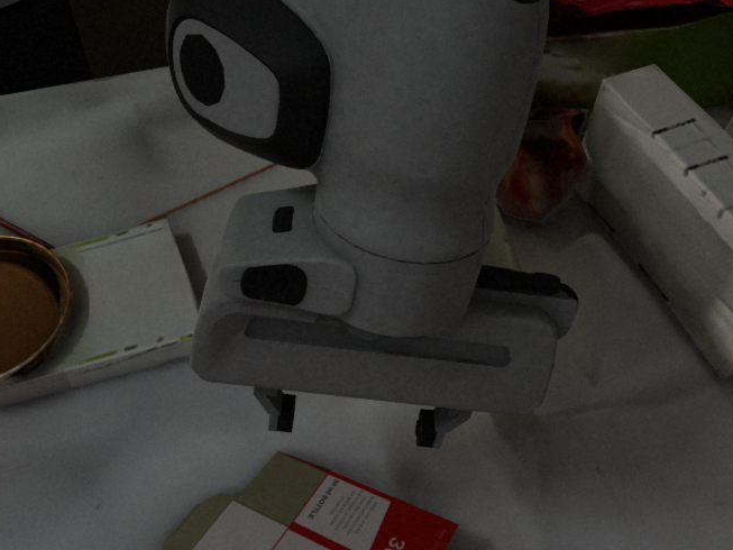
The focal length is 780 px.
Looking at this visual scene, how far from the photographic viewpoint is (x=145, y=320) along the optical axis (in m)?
0.636

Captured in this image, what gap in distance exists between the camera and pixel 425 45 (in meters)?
0.291

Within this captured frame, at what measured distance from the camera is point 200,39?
1.122ft

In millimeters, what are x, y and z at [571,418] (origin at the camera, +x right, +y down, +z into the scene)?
(167, 116, 635)

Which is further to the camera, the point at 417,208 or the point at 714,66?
the point at 714,66

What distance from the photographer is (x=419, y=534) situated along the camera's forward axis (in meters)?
0.526

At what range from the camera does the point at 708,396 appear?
0.652 meters

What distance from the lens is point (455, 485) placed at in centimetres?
59.8

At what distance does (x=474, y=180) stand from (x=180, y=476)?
37.7cm

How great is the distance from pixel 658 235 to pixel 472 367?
1.087 ft

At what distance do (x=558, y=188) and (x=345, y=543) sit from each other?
0.371m

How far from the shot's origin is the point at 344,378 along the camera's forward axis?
0.430m

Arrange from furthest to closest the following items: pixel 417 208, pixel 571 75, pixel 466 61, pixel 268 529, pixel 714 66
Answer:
pixel 714 66 → pixel 571 75 → pixel 268 529 → pixel 417 208 → pixel 466 61

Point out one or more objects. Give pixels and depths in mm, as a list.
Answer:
- flattened cardboard box (314,542): 534 mm
- small white box (128,332): 629 mm

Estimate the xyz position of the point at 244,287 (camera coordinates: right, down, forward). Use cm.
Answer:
(-5.8, 0.6, 37.1)

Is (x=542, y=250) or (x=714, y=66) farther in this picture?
(x=714, y=66)

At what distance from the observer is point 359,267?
1.169ft

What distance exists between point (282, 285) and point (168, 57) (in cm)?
11.9
